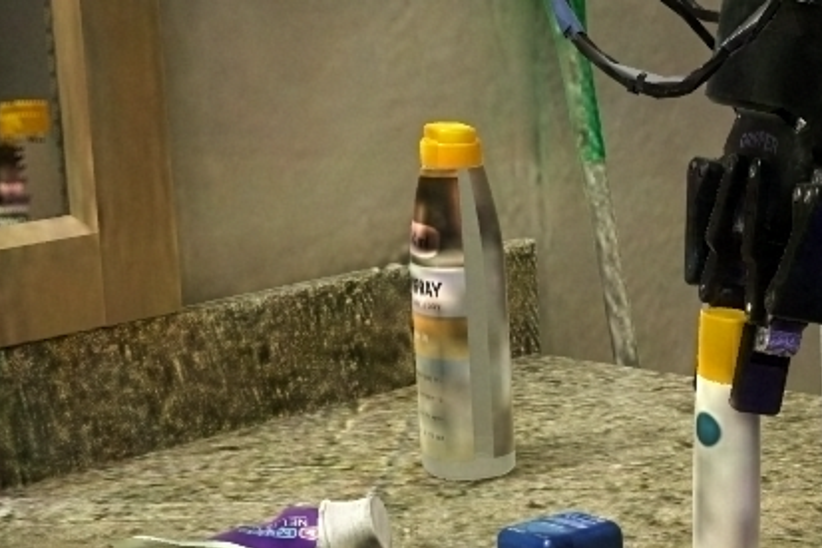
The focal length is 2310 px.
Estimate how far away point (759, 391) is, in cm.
97.4
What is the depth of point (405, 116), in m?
1.525
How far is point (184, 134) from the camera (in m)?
1.392
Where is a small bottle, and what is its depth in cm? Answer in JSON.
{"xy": [727, 475], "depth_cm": 98.4}
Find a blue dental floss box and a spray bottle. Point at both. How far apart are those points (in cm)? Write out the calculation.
Blue dental floss box: at (582, 535), depth ≈ 111.1 cm
Spray bottle: at (454, 232), depth ≈ 125.6 cm
Gap across the image ≈ 16.8 cm
Depth gap = 125.6 - 111.1 = 14.5 cm
Straight-line distance = √(gap across the image² + depth gap²) = √(16.8² + 14.5²) = 22.2 cm
